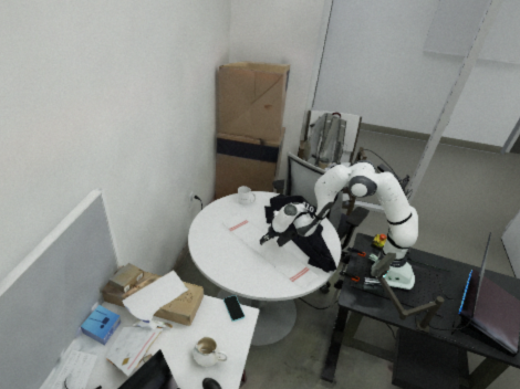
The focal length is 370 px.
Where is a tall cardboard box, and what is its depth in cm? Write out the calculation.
Location: (251, 113)
Edge pixels: (245, 136), (254, 62)
Apparent size = √((254 − 245)² + (136 − 62)²) = 75 px
Physical size ≈ 59.1 cm
Distance from the camera = focal length × physical size ÷ apparent size = 370 × 59.1 ÷ 75 = 291.6 cm
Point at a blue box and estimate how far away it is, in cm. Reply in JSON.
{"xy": [107, 322], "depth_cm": 167.1}
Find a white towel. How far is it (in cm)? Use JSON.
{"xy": [301, 272], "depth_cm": 202.7}
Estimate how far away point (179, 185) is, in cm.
261.9
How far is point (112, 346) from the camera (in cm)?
161.1
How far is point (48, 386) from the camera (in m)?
1.49
